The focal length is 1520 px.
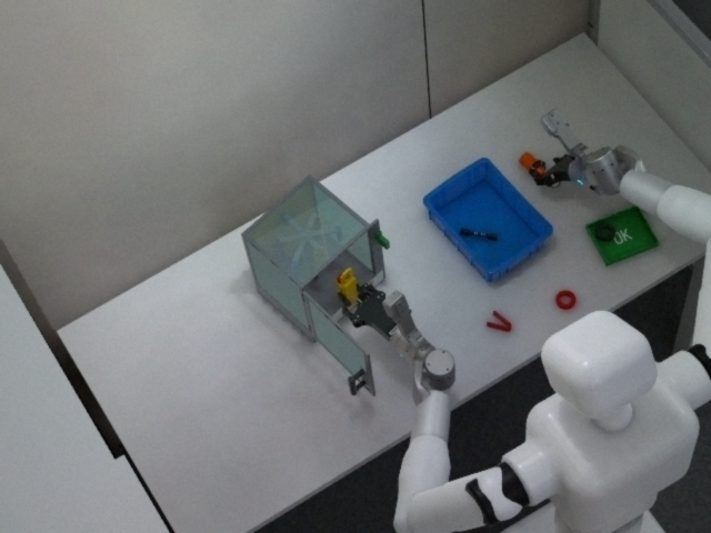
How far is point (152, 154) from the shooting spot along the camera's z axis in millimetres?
3000

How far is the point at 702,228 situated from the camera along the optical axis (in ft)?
9.339

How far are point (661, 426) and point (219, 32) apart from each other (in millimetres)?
1075

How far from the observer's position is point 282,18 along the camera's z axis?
2895mm

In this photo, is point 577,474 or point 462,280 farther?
point 462,280

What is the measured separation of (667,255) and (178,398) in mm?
1085

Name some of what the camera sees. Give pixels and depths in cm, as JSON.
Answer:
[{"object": "cabinet", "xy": [327, 244], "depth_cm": 304.3}, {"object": "blue box", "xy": [468, 190], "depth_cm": 337.0}, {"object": "tray", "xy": [634, 222], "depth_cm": 330.0}]

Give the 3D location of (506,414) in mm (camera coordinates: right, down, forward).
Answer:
(387, 382, 3910)

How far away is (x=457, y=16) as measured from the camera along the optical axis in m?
3.223

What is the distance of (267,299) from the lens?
327.0cm

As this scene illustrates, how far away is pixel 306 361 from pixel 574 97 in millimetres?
885

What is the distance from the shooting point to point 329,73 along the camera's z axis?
3124 millimetres

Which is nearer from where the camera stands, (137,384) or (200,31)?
(200,31)

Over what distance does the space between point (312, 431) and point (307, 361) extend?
16.0 centimetres

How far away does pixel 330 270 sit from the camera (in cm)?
324.8

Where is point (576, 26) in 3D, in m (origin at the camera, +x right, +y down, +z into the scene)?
(0.513, -0.559, 3.533)

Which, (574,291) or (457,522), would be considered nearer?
(457,522)

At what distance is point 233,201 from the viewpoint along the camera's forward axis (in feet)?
10.813
